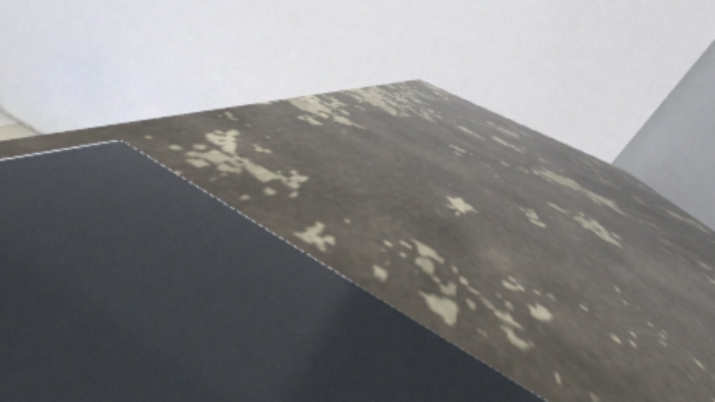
Q: How long would a straight line from point x=186, y=260 to point x=309, y=273 be?
[A] 1.9 inches
[B] 2.9 inches
[C] 1.2 inches
A: C
Q: Please tell me the depth of point x=186, y=260 as seen from the camera.
[A] 5.4 inches
[B] 3.1 inches
[C] 1.0 inches
[D] 1.8 inches
A: B
Q: Estimate the camera's range to point x=309, y=273.
[A] 3.8 inches
[B] 1.1 inches
[C] 2.1 inches
[D] 0.6 inches
A: A
Q: Tell me the distance between point x=424, y=388 and point x=186, y=224.
[A] 1.4 inches
[B] 2.6 inches
[C] 0.4 inches
[D] 0.8 inches
A: B
Q: Does point x=424, y=388 fall at a range of less than 1.8 inches from the camera?
[A] Yes
[B] No
A: B
